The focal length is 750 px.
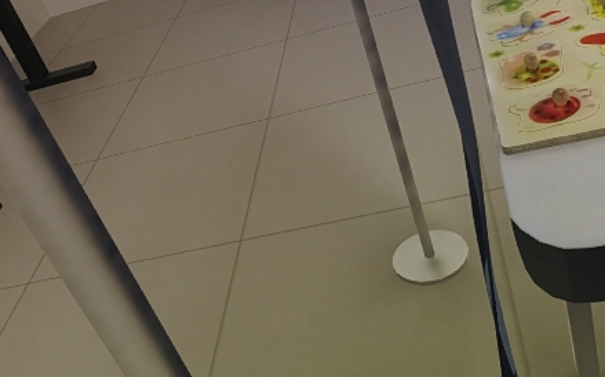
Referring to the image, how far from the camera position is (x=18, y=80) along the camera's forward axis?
228 millimetres

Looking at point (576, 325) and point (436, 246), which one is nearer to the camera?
point (576, 325)

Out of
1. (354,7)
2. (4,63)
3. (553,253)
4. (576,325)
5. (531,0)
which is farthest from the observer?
(354,7)

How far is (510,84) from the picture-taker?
560 mm

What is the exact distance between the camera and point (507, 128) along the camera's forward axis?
1.687 ft

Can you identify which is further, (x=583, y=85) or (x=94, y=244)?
(x=583, y=85)

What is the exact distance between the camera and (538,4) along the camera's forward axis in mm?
657

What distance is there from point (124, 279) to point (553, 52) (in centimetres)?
42.9

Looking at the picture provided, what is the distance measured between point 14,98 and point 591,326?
1.092m

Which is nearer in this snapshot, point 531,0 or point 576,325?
point 531,0

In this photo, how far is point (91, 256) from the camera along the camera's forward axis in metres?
0.254

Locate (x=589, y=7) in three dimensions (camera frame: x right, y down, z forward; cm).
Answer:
(24.1, -15.2, 62.2)

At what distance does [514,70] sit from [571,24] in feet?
0.260

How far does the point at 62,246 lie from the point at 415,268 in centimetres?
133.1

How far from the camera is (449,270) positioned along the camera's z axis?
4.921ft

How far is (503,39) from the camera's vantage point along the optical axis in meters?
0.623

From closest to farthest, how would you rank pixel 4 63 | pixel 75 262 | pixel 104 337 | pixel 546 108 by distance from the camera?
1. pixel 4 63
2. pixel 75 262
3. pixel 104 337
4. pixel 546 108

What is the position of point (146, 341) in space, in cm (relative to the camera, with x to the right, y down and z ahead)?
(-5.8, 5.7, 27.8)

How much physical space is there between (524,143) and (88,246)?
330 millimetres

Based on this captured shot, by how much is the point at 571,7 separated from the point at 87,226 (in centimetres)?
51.5

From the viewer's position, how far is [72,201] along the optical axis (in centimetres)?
24.5

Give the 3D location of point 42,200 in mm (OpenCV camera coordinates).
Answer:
(-83, 4, 239)

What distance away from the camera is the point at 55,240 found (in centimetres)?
24.7
